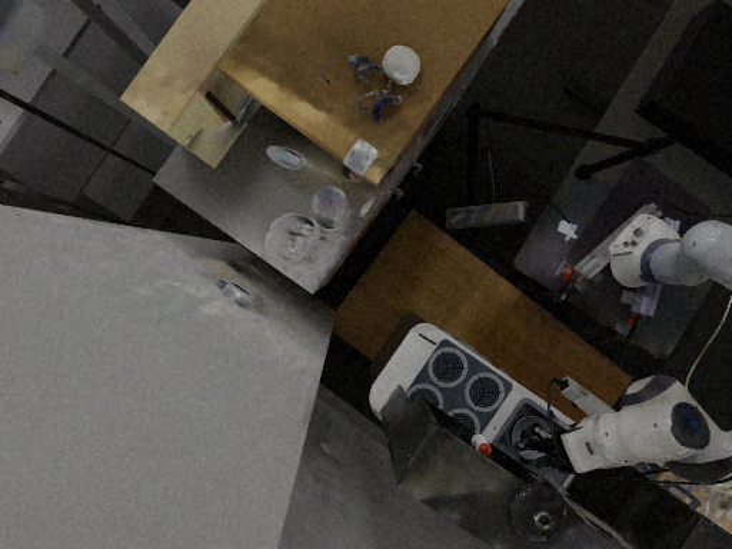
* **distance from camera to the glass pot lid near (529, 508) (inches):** 32.2
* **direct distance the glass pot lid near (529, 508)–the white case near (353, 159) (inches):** 29.8
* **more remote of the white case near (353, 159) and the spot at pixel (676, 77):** spot at pixel (676, 77)
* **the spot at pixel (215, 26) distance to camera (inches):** 27.3
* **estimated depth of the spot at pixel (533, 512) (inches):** 32.2
